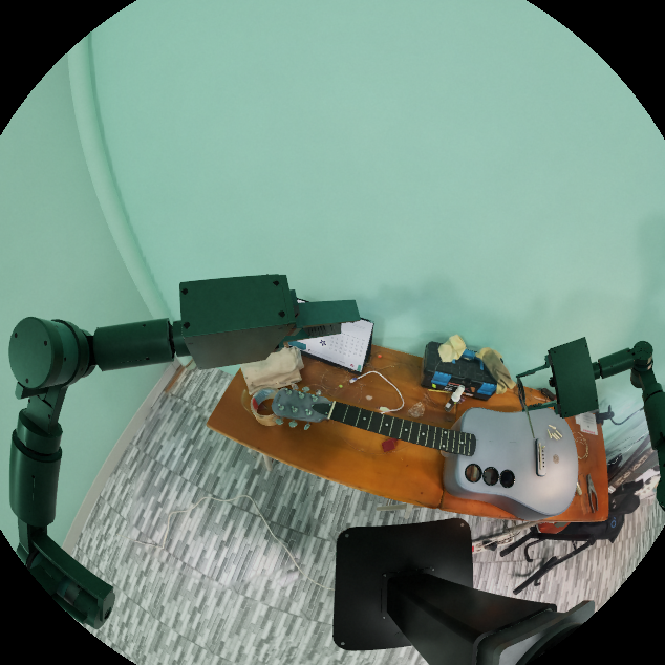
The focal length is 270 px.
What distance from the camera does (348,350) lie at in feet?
2.461

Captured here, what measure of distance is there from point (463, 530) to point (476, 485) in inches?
16.00

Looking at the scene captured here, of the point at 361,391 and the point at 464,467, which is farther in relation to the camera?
the point at 361,391

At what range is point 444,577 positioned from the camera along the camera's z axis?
546mm

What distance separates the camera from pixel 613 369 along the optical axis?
0.305 m

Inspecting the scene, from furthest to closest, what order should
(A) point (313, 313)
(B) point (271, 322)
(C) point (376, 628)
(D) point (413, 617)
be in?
1. (C) point (376, 628)
2. (D) point (413, 617)
3. (A) point (313, 313)
4. (B) point (271, 322)

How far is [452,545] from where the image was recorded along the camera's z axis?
24.46 inches

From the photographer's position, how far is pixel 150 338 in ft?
0.655

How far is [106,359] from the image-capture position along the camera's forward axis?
180mm

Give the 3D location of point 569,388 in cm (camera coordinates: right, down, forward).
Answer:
(47.7, 11.3, 37.7)

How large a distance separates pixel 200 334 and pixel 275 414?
1.719 feet

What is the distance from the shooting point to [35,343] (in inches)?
4.06

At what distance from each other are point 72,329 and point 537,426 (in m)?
0.916

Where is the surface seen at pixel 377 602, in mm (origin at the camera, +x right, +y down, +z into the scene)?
(140, 838, 509)

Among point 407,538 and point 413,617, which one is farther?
point 407,538

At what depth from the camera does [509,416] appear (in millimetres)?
573

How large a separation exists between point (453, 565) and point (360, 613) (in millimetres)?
339

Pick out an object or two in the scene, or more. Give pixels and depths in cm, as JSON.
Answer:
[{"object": "yellow cloth", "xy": [455, 350], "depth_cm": 70.3}, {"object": "acoustic guitar", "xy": [530, 467], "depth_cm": 47.3}, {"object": "yellow-beige cloth", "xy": [505, 381], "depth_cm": 62.9}]
